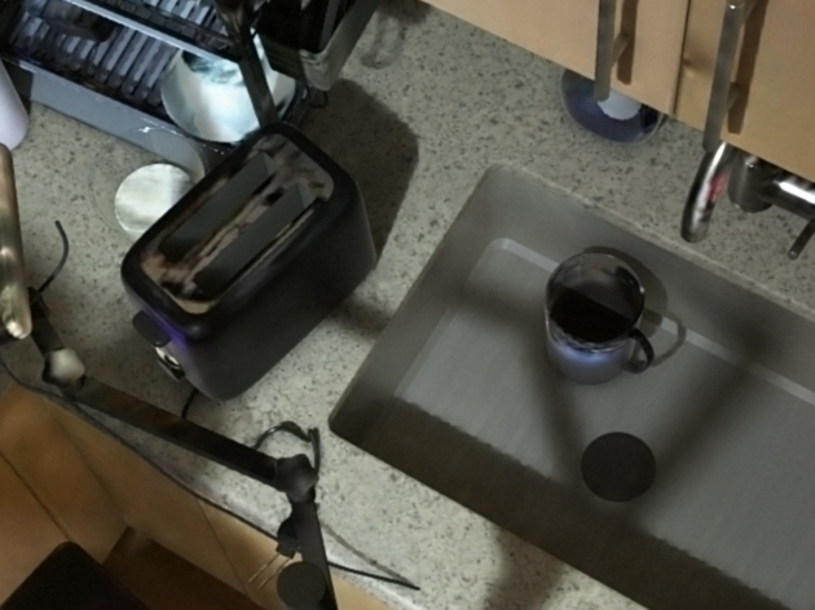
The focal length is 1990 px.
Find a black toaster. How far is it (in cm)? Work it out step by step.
Position in the image: (208, 272)
Opposite edges: (155, 348), (346, 171)
Span in pixels = sqrt((346 - 155)^2 + (348 - 171)^2) = 260 px
Real span: about 26.3 cm
Depth = focal length * real span / span in pixels = 1990 * 26.3 / 260 = 201.3 cm
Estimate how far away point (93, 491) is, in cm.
272.4
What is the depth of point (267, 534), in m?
1.975
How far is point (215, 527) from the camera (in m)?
2.484
